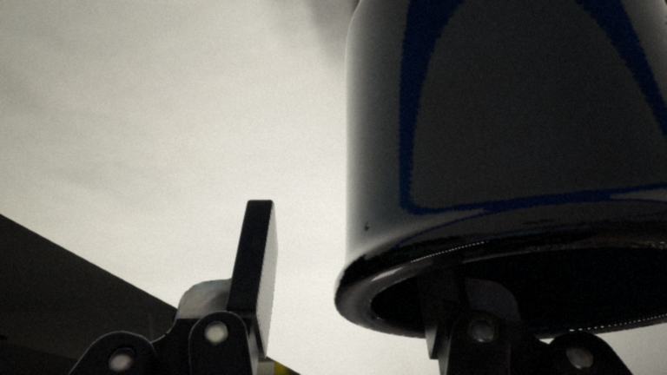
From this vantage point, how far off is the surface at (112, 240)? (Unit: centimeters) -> 35.0 cm
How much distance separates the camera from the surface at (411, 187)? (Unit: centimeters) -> 11.2 cm
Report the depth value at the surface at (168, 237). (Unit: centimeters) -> 34.6 cm
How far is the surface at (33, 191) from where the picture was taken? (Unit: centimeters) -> 28.4 cm
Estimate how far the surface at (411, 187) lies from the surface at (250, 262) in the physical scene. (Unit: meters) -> 0.043 m
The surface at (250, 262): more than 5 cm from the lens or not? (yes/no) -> yes
